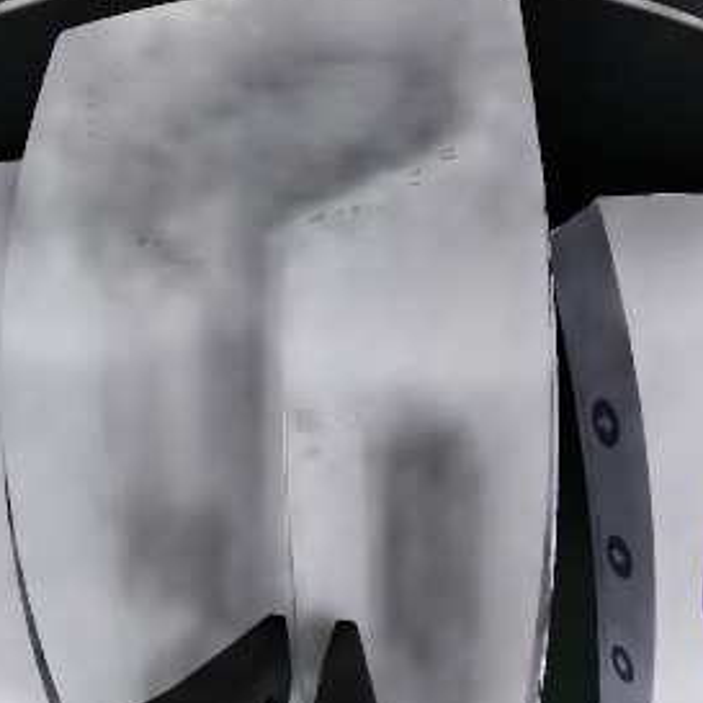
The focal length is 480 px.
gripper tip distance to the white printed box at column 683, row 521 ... 0.08 meters
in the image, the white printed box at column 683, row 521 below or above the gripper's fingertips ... above
